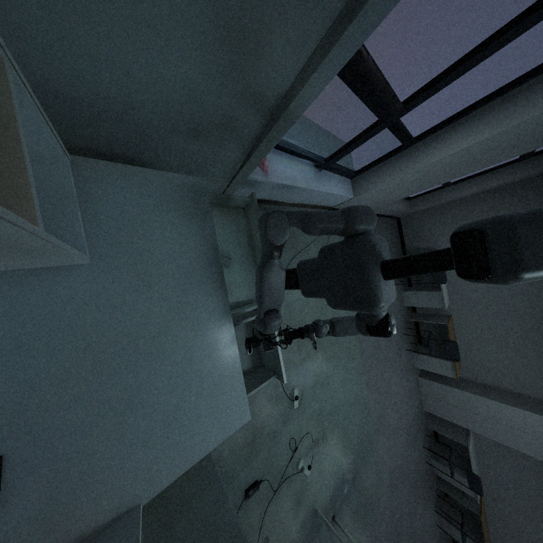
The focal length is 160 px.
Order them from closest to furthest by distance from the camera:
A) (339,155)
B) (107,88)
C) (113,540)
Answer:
(113,540) → (107,88) → (339,155)

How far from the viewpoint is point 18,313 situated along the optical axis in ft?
1.236

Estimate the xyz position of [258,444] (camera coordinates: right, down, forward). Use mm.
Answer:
(-119, 1566, 1491)

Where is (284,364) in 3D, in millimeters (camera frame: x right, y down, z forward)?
(141, 993, 1756)

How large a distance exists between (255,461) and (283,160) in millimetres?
2697

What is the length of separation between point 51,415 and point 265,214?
0.730m

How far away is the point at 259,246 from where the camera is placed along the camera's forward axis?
2.826ft

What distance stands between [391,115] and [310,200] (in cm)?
93.4

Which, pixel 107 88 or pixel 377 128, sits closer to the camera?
pixel 107 88

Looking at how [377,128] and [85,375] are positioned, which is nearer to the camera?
[85,375]

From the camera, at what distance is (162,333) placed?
0.532m

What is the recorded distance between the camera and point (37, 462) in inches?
14.66

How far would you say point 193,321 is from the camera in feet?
1.934

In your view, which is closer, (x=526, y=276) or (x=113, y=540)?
(x=526, y=276)

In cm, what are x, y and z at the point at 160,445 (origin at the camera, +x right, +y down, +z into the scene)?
(-33.8, 53.0, 50.2)

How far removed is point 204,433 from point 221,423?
0.060m

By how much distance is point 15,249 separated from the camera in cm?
26.5

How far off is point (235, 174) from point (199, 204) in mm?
699

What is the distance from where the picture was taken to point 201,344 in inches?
23.51

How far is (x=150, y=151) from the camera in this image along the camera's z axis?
0.851 metres

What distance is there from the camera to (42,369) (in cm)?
38.9

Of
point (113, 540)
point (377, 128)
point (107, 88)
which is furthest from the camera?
point (377, 128)

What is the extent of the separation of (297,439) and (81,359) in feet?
7.222
